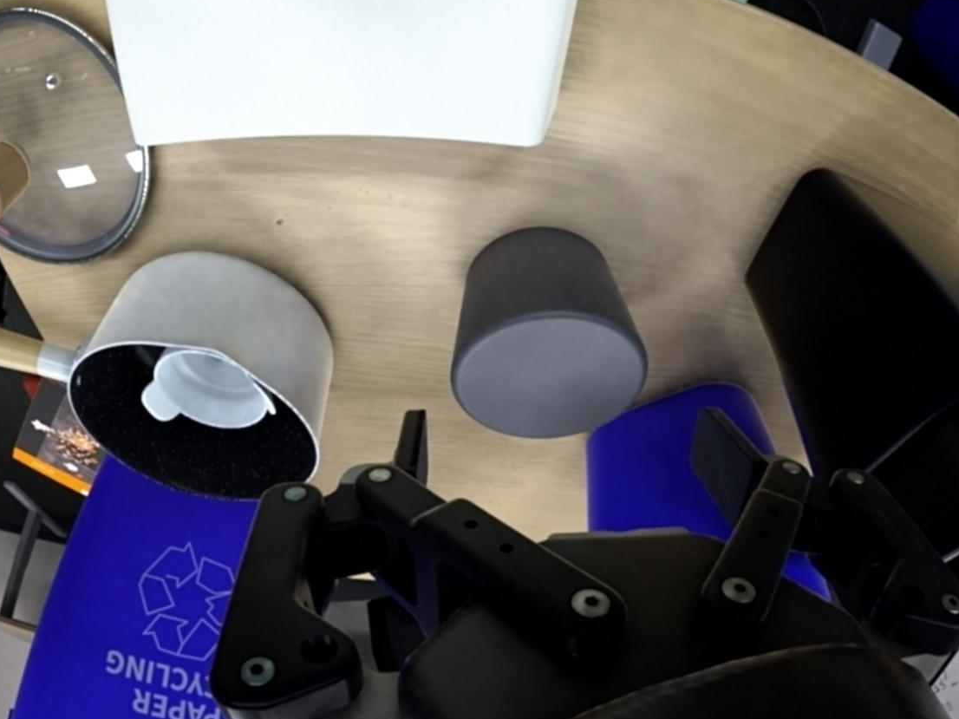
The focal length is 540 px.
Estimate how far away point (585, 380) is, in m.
0.26
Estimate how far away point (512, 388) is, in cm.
26.3
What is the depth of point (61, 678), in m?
0.29
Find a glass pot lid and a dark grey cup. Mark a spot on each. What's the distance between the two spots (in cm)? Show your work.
Glass pot lid: pixel (59, 114), depth ≈ 17.5 cm
Dark grey cup: pixel (540, 374), depth ≈ 25.5 cm
Difference across the image ≈ 26.6 cm
Depth difference = 25.5 - 17.5 = 8.0 cm
Total distance = sqrt(difference across the image^2 + depth difference^2) = sqrt(26.6^2 + 8.0^2) = 27.8 cm
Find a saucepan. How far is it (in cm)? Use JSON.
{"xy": [286, 364], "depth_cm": 27.3}
